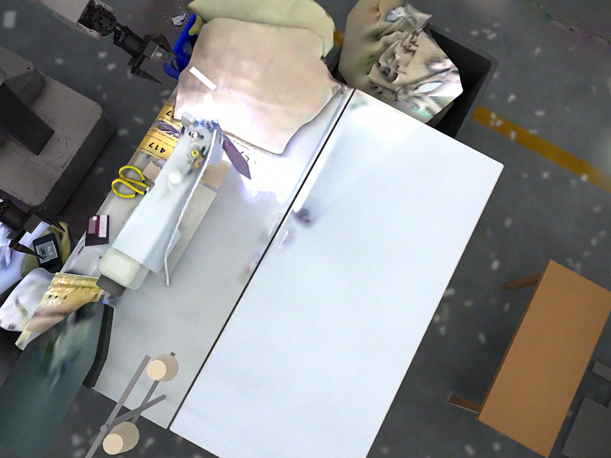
the yellow scissors at pixel (118, 194) depth value	1.78 m
the dark card at pixel (95, 223) depth value	1.76 m
the surface at (159, 228) depth value	1.55 m
the surface at (51, 239) depth value	1.99 m
the surface at (75, 196) depth value	2.55 m
